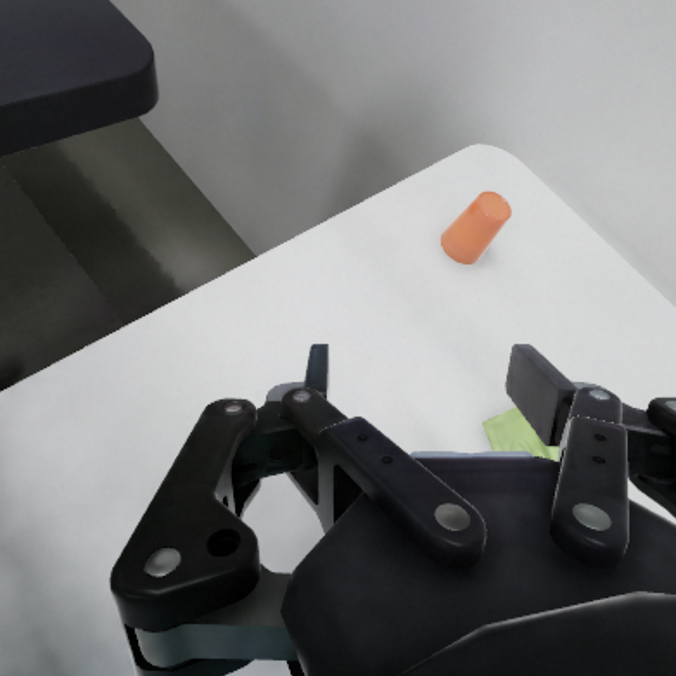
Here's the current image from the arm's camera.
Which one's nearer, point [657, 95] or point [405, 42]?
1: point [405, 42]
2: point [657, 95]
2: point [657, 95]

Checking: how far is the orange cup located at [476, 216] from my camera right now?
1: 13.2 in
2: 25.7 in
1: 13.2 in

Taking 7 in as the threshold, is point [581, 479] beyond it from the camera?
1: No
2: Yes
1: No

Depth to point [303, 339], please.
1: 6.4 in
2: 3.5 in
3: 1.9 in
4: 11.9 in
4: 11.9 in

